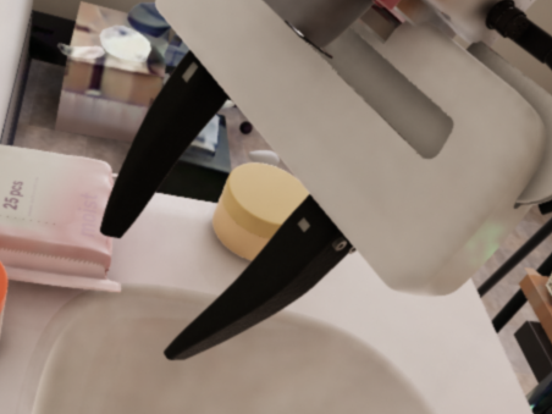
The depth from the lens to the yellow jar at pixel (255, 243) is 482 mm.
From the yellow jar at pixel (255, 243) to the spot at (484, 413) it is 202 mm.
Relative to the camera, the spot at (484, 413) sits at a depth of 472 mm.
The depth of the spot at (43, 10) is 1988 mm.
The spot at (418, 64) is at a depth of 229 mm.
